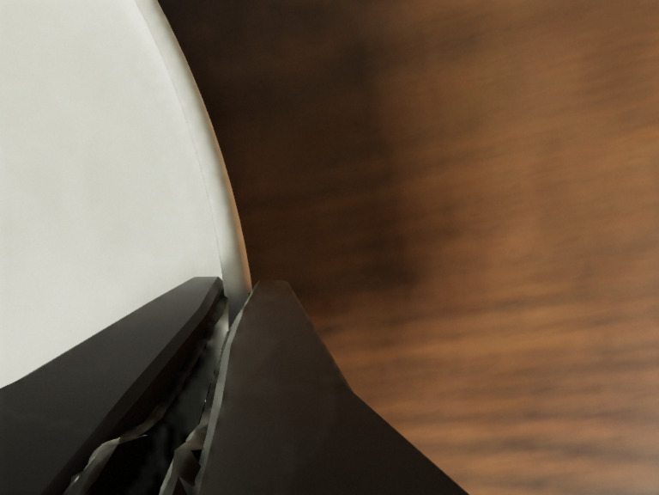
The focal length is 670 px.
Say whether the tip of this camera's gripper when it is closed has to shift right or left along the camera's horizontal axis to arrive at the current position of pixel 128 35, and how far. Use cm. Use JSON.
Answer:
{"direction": "left", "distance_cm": 1.9}

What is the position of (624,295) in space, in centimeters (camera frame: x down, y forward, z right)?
(0.8, 10.7, 4.7)

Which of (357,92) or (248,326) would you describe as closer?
(248,326)

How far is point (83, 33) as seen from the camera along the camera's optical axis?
0.099m

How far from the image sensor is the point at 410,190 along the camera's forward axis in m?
0.116

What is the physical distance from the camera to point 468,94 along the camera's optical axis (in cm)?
11.3

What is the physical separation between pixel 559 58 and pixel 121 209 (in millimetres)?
73

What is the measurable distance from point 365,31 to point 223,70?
1.07 inches

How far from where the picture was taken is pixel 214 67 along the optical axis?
0.126 metres

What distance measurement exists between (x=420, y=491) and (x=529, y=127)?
0.303 ft

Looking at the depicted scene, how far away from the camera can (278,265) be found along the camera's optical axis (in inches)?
4.80

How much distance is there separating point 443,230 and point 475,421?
1.27 inches

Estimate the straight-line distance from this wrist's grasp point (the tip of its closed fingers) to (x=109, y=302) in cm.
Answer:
2.9

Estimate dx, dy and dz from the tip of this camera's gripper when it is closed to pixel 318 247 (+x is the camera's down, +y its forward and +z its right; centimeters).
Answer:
(-0.9, 4.3, 0.7)

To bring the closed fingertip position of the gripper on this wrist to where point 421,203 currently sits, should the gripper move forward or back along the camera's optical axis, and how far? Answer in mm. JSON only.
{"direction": "forward", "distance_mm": 39}

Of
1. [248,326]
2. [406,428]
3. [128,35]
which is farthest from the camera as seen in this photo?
[406,428]

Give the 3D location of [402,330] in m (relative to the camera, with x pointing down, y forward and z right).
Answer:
(0.014, 0.116, 0.013)

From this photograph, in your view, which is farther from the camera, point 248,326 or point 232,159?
point 232,159

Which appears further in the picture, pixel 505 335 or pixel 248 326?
pixel 505 335

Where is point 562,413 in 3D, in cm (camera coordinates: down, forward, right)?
(2.7, 10.9, 3.8)

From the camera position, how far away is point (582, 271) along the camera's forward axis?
108mm

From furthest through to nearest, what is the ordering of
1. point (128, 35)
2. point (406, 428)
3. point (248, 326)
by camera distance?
point (406, 428) → point (128, 35) → point (248, 326)

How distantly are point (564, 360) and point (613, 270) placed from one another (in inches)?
0.64

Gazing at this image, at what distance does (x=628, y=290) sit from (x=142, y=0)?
3.24 inches

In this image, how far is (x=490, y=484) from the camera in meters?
0.112

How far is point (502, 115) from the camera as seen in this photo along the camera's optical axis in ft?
0.367

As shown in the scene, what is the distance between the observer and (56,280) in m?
0.098
